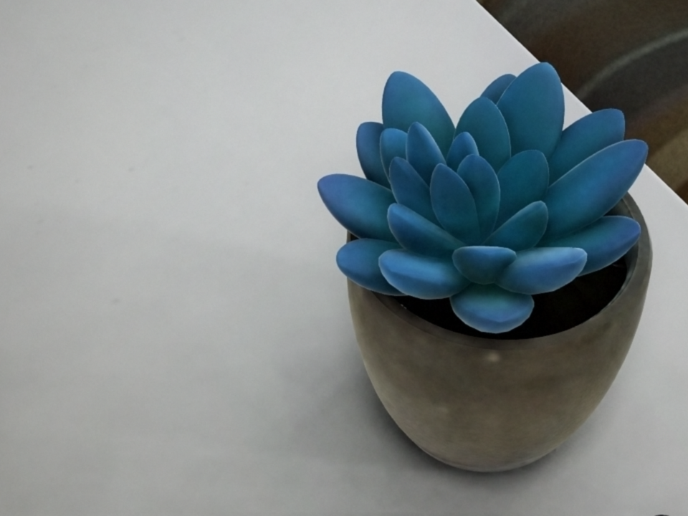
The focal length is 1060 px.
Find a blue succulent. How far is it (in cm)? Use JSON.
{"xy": [520, 225], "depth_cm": 18.8}
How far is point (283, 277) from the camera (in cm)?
27.0
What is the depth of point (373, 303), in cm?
19.5
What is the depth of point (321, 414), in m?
0.241
